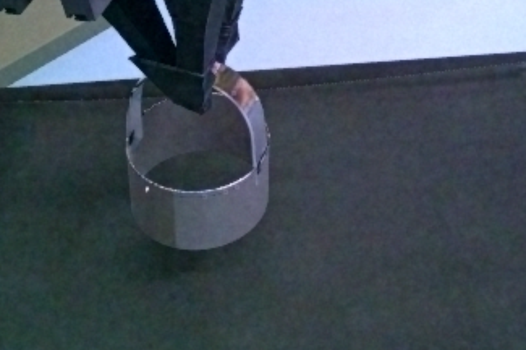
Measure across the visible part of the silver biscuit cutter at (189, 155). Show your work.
Physical size ≈ 5.7 cm
Edge pixels: (126, 155), (268, 155)
Size in the image = 268 - 126 = 142 px
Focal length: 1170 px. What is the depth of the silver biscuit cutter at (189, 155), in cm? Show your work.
Distance from the camera = focal length × physical size / size in the image = 1170 × 5.7 / 142 = 47.0 cm
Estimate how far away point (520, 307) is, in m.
0.49
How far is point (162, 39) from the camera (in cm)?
40.3
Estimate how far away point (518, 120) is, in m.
0.58
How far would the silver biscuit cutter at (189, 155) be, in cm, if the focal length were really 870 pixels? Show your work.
Distance from the camera = focal length × physical size / size in the image = 870 × 5.7 / 142 = 34.9 cm
